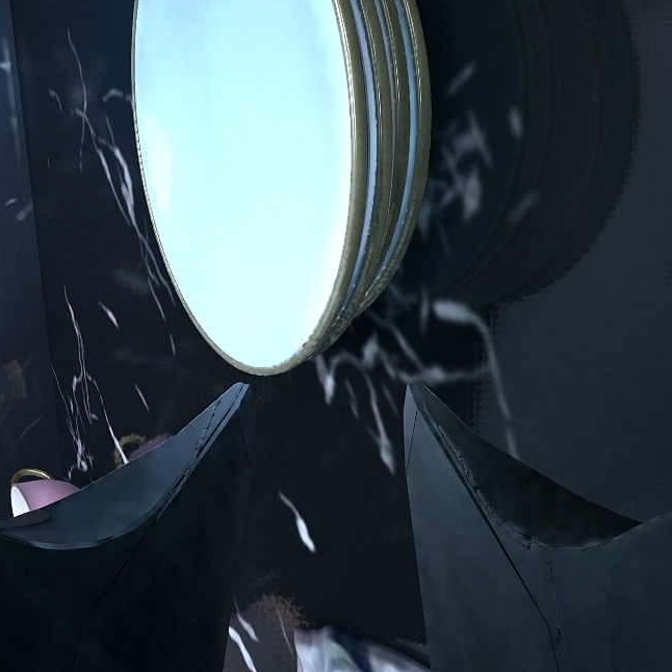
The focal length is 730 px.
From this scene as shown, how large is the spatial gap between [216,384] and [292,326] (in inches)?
6.74

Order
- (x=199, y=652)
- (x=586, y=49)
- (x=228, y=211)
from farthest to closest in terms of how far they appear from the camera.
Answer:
(x=228, y=211) → (x=586, y=49) → (x=199, y=652)

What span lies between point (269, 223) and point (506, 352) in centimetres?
8.1

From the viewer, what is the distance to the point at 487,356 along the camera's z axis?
212 millimetres

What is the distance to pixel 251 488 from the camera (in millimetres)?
363

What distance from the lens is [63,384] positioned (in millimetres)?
615

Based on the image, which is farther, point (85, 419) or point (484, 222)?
point (85, 419)

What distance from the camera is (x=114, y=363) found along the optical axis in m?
0.492

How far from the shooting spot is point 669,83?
15.1 cm

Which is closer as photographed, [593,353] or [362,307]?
[593,353]

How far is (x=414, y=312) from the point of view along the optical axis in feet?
0.766

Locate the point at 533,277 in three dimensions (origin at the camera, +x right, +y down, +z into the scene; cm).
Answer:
(5.2, -1.6, 19.2)

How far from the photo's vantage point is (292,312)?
0.209m

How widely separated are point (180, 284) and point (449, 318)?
0.329 ft

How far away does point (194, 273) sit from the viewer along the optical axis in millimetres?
259

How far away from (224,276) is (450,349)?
0.081 metres

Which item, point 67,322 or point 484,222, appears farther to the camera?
point 67,322

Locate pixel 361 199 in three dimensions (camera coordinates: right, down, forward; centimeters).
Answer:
(0.6, -3.0, 15.9)

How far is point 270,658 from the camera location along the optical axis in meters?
0.392

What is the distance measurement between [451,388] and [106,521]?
0.536 feet

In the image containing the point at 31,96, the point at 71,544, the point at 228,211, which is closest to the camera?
the point at 71,544

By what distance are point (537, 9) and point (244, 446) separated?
0.123 metres

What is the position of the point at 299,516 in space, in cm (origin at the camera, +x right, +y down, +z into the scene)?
(-1.7, 8.1, 32.9)
